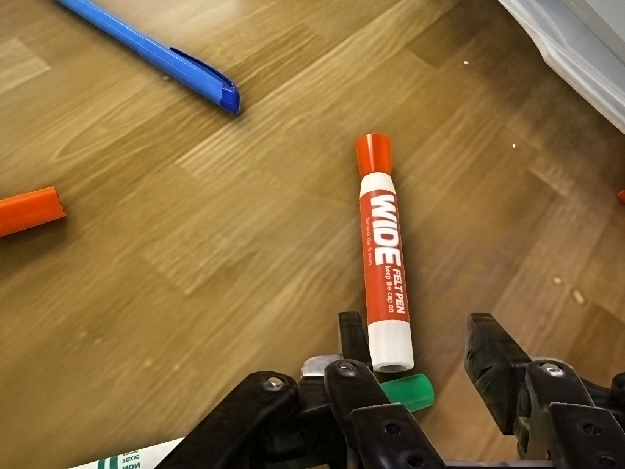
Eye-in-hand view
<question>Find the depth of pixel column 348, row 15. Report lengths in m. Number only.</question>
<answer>0.314</answer>
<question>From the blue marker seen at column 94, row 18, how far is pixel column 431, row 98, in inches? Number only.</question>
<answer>7.6</answer>
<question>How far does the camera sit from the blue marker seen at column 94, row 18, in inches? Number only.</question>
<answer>10.0</answer>
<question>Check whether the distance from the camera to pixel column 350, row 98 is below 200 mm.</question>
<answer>No</answer>
